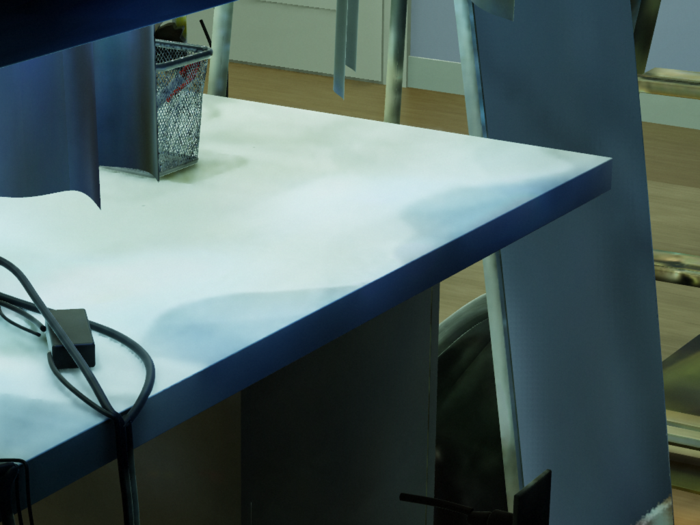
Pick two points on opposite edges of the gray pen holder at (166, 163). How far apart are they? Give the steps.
Physical size ≈ 11.6 cm
Opposite edges: (184, 43), (187, 166)
Size in pixels = √((187 − 184)² + (166 − 43)²) = 123 px
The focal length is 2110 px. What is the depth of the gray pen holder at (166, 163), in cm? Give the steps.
Depth = focal length × physical size / size in pixels = 2110 × 11.6 / 123 = 199.0 cm
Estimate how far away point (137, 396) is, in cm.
141.7
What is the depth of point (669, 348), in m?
3.649
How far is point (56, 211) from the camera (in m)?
1.830
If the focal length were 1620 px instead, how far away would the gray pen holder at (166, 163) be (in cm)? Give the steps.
Depth = focal length × physical size / size in pixels = 1620 × 11.6 / 123 = 152.8 cm
